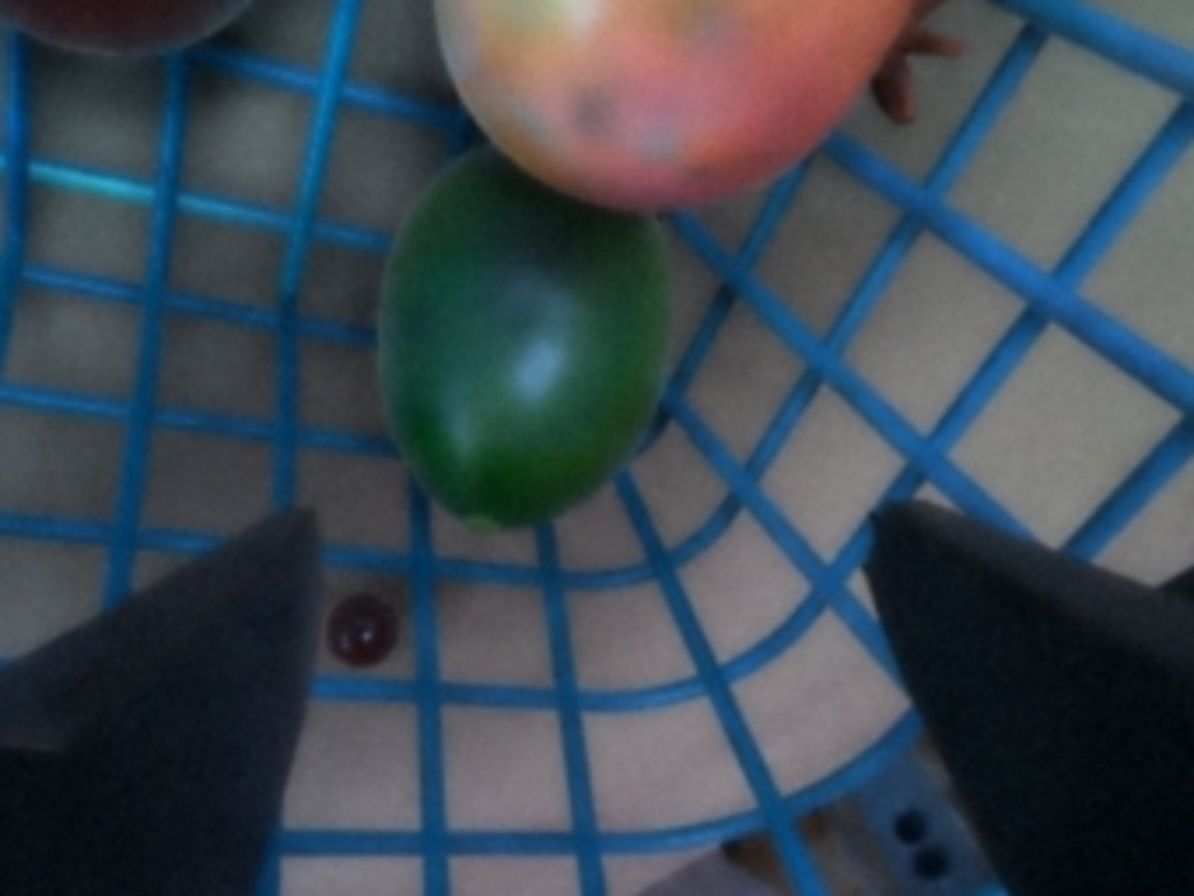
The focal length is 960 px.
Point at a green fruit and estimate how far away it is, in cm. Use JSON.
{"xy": [505, 428], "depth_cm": 16.4}
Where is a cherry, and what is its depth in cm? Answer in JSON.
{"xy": [372, 638], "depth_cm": 27.6}
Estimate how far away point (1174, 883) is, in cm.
6.6
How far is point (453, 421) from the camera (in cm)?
16.6
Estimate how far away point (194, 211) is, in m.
0.201
